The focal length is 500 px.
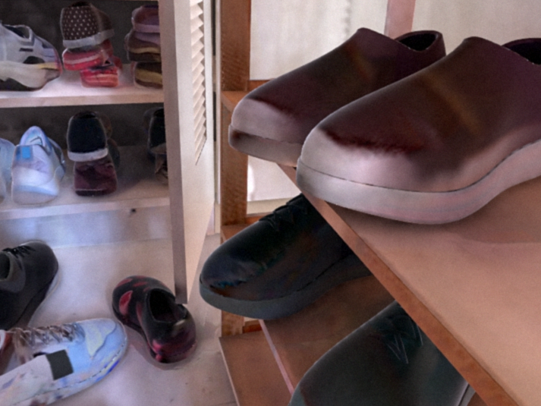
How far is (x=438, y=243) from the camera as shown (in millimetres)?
277

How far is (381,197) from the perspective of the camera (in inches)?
10.83

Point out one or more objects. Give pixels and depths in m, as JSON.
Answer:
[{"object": "maroon sneaker", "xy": [510, 130], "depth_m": 0.324}]

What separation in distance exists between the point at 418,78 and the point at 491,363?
17.8cm

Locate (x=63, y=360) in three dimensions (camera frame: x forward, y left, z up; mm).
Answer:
(675, 274, -207)

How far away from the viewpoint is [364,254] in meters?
0.274

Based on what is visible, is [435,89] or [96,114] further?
[96,114]

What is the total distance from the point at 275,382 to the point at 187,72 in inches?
16.96

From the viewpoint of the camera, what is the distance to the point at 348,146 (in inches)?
10.76

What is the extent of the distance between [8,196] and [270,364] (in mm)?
665

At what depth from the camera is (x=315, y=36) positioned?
0.971 metres

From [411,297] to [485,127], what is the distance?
0.128 m

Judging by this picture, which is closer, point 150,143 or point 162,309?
point 162,309

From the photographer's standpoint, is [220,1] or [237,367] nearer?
[220,1]

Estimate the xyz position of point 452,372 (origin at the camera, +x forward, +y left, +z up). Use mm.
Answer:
(365, -131, -122)

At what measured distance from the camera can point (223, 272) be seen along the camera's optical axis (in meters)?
0.480

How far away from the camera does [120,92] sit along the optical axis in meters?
0.965

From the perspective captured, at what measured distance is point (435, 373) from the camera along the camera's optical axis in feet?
1.176
